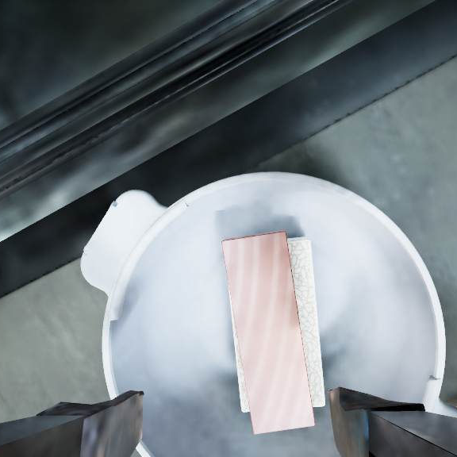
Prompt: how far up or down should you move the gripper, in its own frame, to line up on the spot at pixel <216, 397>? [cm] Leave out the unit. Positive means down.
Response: 3.2

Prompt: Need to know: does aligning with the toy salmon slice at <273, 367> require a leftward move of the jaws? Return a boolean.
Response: false

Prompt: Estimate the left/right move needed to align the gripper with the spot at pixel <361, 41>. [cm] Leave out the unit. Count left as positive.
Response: -5.5

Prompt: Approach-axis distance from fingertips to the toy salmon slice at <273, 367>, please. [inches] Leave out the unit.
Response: 1.2

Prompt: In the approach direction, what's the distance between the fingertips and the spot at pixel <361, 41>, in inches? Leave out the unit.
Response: 3.0

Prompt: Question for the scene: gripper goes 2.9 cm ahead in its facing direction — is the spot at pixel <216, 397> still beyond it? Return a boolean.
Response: true

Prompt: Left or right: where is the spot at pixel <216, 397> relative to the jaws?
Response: left

